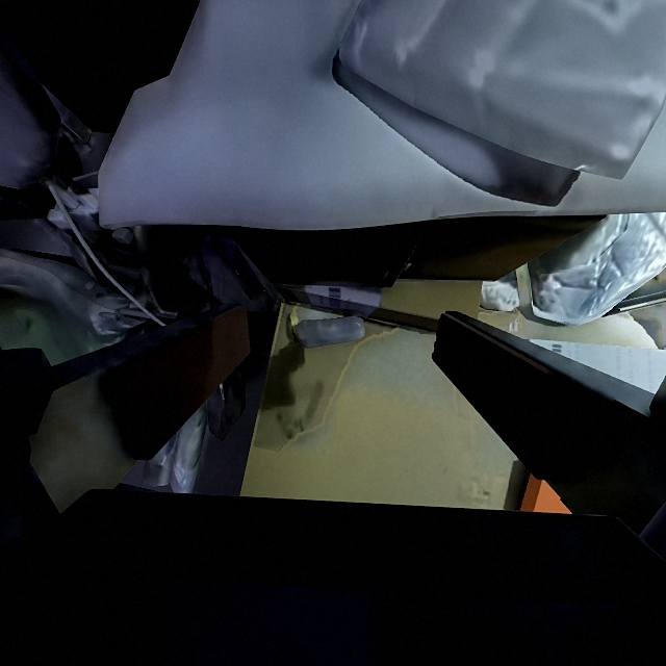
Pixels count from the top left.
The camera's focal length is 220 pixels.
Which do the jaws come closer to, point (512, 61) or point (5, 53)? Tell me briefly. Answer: Point (512, 61) is the nearer one.
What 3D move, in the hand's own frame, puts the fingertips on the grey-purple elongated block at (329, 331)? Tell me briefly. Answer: The fingertips need to go 0.009 meters left, 0.035 meters down and 0.090 meters forward.
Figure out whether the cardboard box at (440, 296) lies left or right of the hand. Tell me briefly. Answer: right
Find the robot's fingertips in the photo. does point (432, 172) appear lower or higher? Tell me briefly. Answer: Point (432, 172) is higher in the photo.
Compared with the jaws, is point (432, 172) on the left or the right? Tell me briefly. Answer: My answer: right.
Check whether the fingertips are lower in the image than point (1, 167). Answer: Yes.
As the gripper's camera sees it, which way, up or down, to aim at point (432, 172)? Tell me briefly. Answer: Move up in the image.
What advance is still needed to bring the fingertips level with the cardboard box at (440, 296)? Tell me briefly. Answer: The cardboard box at (440, 296): 0.081 meters.
